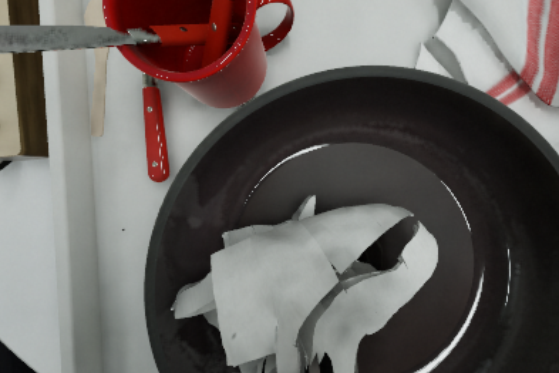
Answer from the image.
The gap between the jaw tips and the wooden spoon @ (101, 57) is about 29.5 centimetres.
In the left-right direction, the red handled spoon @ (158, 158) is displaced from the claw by 12.6 centimetres left.
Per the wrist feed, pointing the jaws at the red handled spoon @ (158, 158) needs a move up.
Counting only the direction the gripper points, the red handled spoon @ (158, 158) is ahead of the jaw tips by 7.2 centimetres.
